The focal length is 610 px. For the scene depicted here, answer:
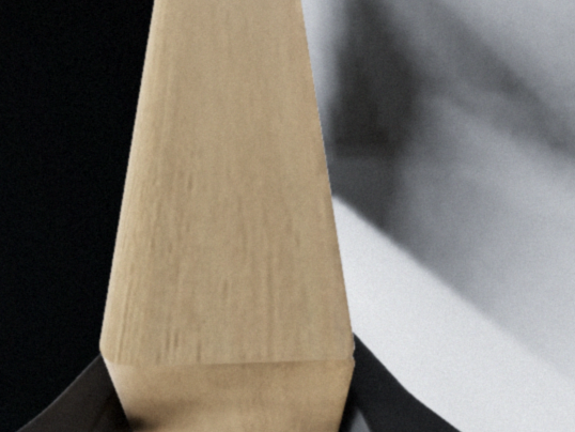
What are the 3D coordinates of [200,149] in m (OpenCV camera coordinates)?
(-0.012, -0.009, 0.084)

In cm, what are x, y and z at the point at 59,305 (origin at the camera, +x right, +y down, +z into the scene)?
(-45.9, 17.8, 122.3)

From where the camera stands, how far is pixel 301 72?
0.315ft

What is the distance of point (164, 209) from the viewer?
0.252ft

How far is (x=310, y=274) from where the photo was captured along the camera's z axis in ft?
0.235

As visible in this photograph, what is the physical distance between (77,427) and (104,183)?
1150mm

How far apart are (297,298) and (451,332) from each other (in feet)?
0.467

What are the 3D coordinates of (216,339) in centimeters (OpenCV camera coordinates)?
(-0.8, 1.3, 6.6)

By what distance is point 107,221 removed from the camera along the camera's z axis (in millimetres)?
1211

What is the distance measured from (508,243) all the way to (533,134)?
3.4 cm

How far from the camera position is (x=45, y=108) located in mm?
1032

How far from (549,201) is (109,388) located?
10.8 cm

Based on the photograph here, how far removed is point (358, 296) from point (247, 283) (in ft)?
0.584

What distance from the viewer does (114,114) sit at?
1.124 metres

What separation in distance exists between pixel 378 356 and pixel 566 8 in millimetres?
164

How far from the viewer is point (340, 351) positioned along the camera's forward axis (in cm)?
6.6

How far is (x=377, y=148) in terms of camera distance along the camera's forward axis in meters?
0.191

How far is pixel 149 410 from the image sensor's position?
7.2 cm
